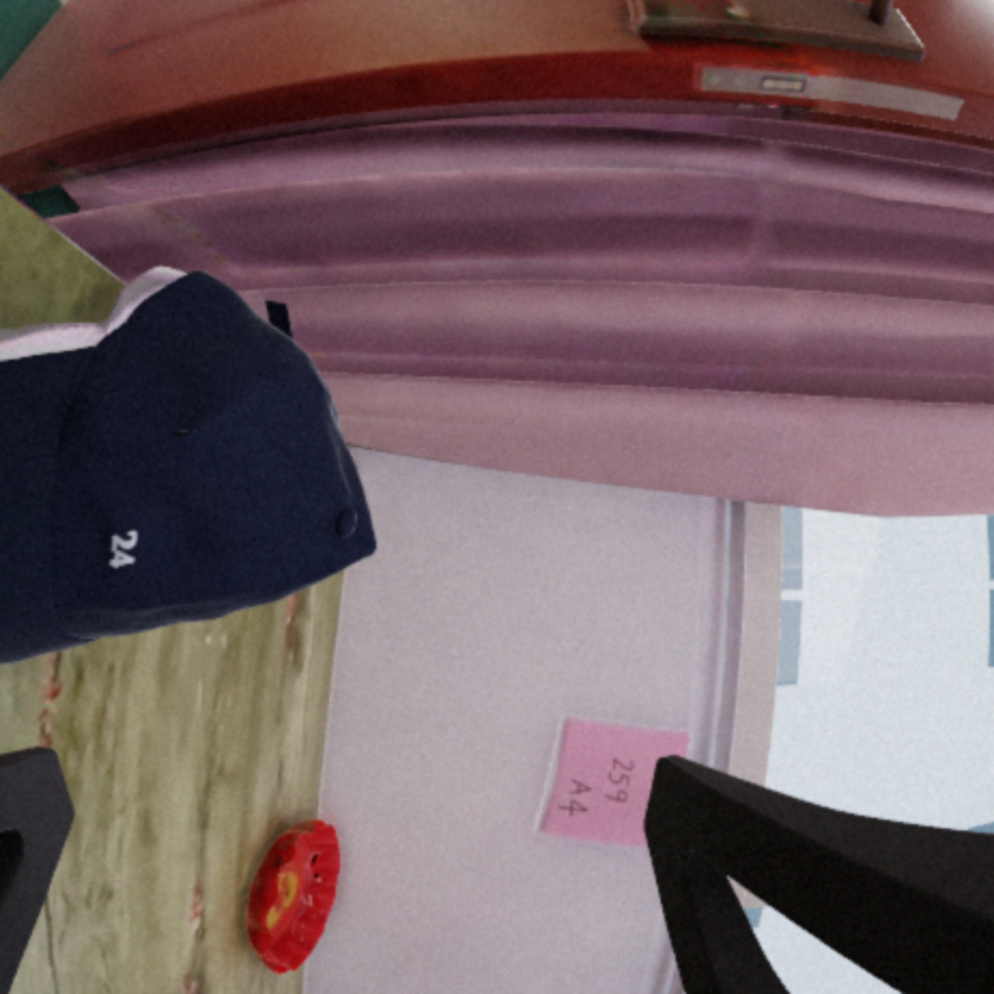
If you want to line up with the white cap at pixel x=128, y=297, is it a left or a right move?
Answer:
left
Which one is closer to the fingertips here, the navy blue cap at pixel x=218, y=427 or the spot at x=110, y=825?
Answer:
the navy blue cap at pixel x=218, y=427
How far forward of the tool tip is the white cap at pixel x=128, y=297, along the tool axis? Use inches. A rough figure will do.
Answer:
9 inches
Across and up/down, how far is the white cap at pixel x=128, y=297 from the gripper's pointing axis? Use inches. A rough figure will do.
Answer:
left 5 inches, up 4 inches
